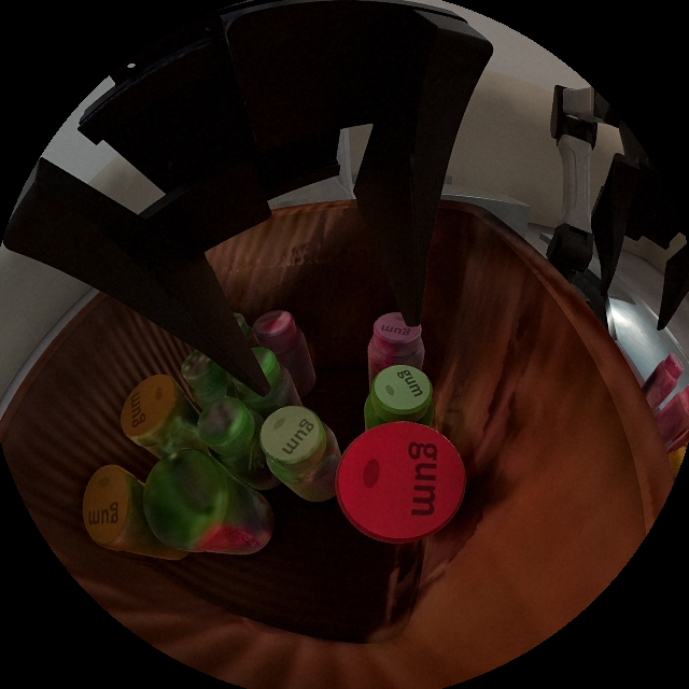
Along the depth axis, the spot at (336, 306) lies beyond the small green container located at (314, 480) by 0.104 metres.
The camera sees the spot at (379, 265) at a depth of 0.206 metres.
Of the spot at (441, 304) and the spot at (404, 167), the camera is closer to the spot at (404, 167).
Between the small green container located at (314, 480) and the spot at (438, 383), the distance is 0.155 metres.
The distance from the camera to the spot at (340, 423) comes out to 0.224 metres.
In camera coordinates, the spot at (438, 383) has a depth of 0.230 metres.
